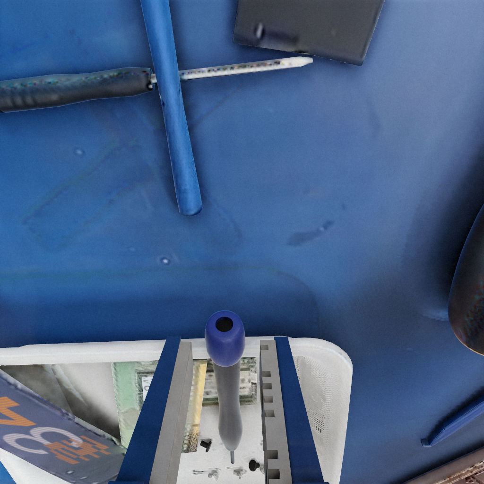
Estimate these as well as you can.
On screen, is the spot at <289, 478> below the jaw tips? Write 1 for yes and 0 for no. 1.
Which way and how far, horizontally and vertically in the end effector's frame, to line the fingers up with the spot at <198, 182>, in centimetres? Shift 0.8 centimetres left and 4.3 centimetres up.
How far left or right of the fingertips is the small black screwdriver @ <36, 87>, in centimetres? About 4.4 centimetres left.
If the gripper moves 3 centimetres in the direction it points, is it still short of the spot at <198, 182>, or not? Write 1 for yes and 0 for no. 0
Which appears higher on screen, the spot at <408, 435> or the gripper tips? In the photo, the gripper tips appear higher than the spot at <408, 435>.
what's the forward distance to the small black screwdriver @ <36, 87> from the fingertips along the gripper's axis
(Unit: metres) 0.012 metres more.
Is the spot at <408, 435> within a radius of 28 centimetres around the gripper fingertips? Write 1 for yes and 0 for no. 1
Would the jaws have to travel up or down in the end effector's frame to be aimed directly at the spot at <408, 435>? Move the gripper down.
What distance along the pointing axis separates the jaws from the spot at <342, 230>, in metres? Roughly 0.027 metres ahead of the tips.
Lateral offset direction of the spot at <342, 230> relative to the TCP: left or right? That's right.
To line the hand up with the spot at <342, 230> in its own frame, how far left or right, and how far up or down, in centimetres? Go 3.4 centimetres right and 2.6 centimetres up.
